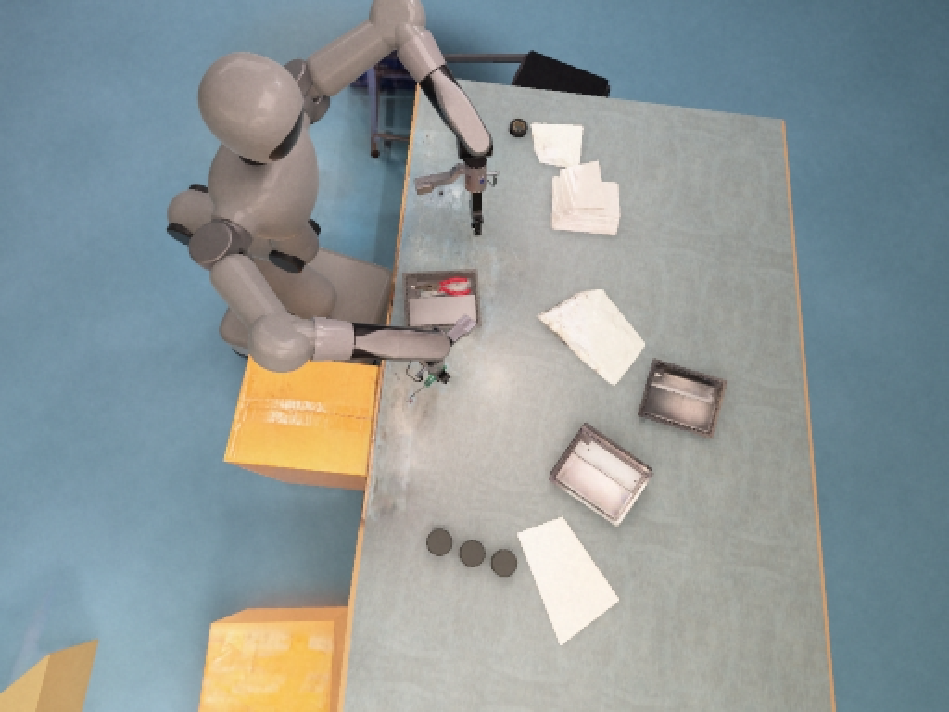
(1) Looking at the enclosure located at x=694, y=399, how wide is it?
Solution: 0.2 metres
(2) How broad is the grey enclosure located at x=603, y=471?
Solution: 0.2 metres
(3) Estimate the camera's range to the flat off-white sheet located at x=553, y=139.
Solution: 1.9 metres
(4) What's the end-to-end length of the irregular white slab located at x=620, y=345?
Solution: 0.3 metres
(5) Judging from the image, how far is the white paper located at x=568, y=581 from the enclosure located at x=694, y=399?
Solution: 0.6 metres
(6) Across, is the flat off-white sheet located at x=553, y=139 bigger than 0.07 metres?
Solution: yes
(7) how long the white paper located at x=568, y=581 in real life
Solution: 0.3 metres
